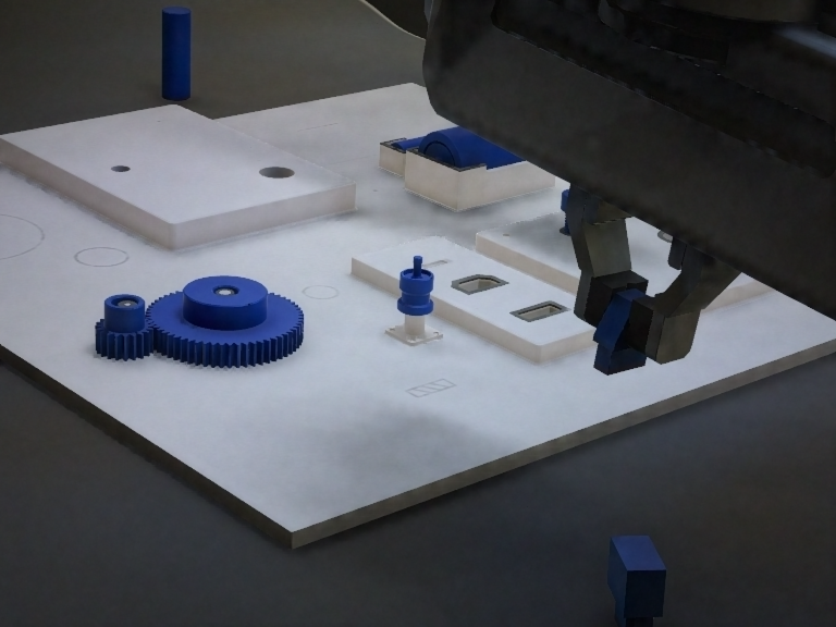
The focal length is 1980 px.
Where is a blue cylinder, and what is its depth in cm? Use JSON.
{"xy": [173, 60], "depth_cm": 109.6}
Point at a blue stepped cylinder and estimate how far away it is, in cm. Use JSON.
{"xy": [421, 281], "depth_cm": 78.1}
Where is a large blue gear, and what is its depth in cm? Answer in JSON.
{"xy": [254, 315], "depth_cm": 77.0}
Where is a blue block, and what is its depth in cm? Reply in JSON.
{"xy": [617, 354], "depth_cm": 64.4}
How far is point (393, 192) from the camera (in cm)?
96.0
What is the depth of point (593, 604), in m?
0.621
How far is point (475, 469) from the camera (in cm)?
69.1
